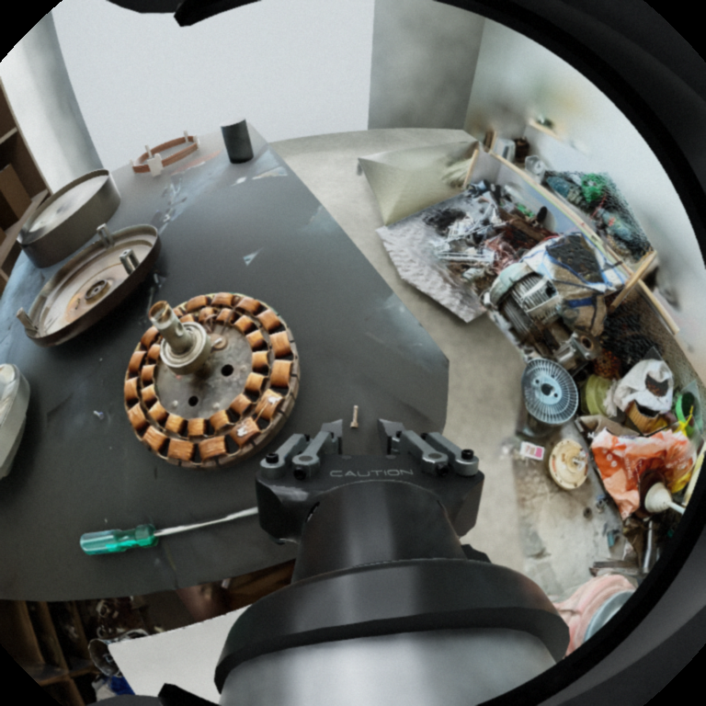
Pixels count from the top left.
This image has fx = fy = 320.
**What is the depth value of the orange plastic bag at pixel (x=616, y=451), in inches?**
29.8 in

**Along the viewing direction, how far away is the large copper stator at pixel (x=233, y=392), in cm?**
20.6 cm

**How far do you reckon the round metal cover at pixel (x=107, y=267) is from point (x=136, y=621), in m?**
1.063 m

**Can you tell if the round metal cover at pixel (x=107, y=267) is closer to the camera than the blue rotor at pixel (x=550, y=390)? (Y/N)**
Y

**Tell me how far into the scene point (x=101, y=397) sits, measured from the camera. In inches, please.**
9.5 in

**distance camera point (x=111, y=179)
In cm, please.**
38.0 cm

